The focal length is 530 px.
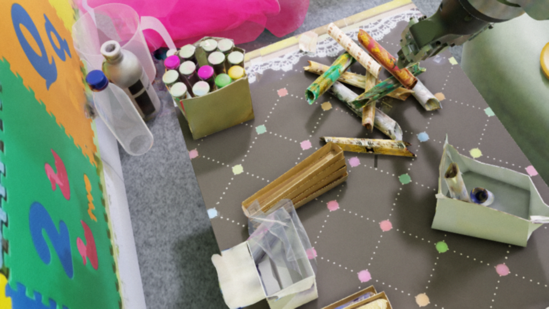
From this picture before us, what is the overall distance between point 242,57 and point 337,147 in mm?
173

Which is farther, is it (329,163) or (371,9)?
(371,9)

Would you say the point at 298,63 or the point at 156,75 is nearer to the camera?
the point at 298,63

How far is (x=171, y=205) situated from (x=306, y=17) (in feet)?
1.688

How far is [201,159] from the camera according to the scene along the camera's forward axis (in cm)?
72.4

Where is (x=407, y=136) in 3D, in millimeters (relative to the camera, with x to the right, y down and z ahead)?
(175, -24, 700)

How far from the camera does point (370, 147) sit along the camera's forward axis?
2.262 ft

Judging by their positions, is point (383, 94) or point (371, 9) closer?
point (383, 94)

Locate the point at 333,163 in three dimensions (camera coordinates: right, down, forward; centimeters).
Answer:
(7.2, 1.1, 64.4)

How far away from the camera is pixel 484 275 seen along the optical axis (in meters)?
0.595

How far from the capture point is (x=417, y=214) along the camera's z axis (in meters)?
0.642

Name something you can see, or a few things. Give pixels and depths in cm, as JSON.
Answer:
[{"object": "cream roll", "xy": [342, 36], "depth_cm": 74.8}]

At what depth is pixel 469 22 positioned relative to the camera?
497 mm

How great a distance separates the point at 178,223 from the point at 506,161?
0.563 m

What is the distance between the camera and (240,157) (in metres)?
0.717

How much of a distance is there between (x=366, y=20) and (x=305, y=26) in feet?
1.192

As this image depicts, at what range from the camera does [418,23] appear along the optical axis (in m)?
0.535

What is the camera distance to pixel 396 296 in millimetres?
596
